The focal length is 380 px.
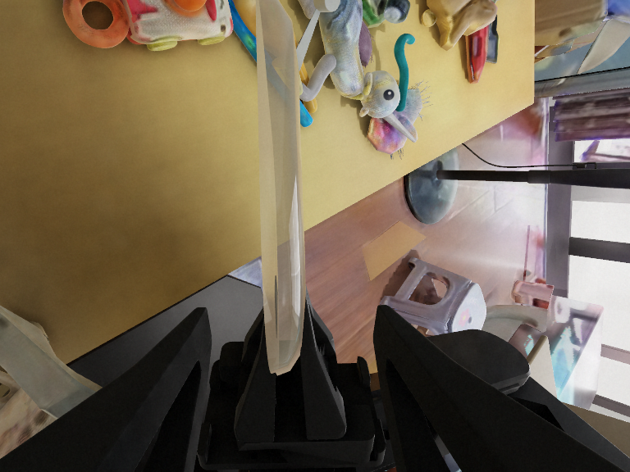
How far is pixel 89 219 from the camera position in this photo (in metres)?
0.29

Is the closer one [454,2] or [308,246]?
[454,2]

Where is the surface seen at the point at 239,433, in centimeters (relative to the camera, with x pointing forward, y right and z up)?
(18.4, -3.7, -9.8)

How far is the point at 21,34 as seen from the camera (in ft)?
0.80

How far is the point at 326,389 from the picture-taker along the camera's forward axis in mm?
183

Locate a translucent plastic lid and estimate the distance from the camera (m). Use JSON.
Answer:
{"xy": [281, 242], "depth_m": 0.107}

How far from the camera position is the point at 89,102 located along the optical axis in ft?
0.91

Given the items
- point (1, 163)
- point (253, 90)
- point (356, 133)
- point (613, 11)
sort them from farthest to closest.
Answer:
point (613, 11) > point (356, 133) > point (253, 90) > point (1, 163)

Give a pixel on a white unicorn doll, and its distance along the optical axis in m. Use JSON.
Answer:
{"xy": [353, 48], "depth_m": 0.410}

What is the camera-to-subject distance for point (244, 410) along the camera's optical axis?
18.2cm

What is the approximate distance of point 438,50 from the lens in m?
0.61

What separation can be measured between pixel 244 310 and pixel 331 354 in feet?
1.68

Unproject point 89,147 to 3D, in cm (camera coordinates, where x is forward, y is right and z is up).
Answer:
(28.2, -17.6, 7.0)

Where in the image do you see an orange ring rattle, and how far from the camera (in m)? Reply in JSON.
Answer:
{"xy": [116, 34], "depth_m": 0.260}

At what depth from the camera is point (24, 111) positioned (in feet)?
0.82

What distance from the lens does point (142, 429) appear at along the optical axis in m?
0.06

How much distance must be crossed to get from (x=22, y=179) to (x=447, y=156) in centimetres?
158.1

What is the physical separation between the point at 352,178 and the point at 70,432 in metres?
0.47

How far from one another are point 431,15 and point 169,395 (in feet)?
2.04

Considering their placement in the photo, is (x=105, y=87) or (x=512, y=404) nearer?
(x=512, y=404)
